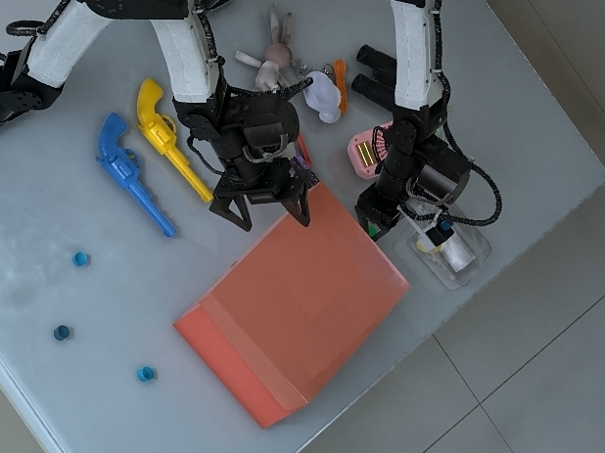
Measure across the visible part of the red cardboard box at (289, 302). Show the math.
Real span ≈ 21.4 cm
Opposite edges: (242, 254), (346, 360)
Span in the image = √((346 − 242)² + (360 − 254)²) = 148 px
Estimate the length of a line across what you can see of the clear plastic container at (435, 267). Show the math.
Real span ≈ 11.4 cm
Opposite edges: (410, 234), (454, 289)
Span in the image = √((454 − 410)² + (289 − 234)²) = 70 px
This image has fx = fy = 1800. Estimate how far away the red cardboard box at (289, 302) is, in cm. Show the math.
Distance = focal length × real span / span in the image = 1800 × 21.4 / 148 = 260.3 cm
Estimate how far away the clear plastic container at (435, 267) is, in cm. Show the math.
Distance = focal length × real span / span in the image = 1800 × 11.4 / 70 = 293.1 cm
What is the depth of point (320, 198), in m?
2.682
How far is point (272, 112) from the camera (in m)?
2.409
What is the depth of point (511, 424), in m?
3.456
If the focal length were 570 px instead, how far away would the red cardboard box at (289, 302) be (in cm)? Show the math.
Distance = focal length × real span / span in the image = 570 × 21.4 / 148 = 82.4 cm
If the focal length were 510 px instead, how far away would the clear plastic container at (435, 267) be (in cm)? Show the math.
Distance = focal length × real span / span in the image = 510 × 11.4 / 70 = 83.1 cm
